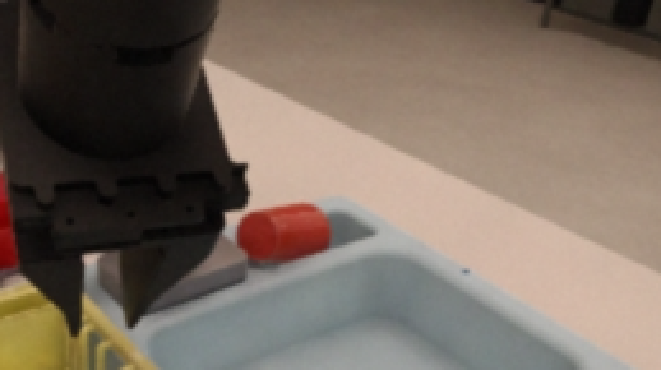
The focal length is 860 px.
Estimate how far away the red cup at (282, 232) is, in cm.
54.3
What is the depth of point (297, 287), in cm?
54.4
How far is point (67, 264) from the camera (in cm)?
29.3
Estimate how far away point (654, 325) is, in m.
0.70
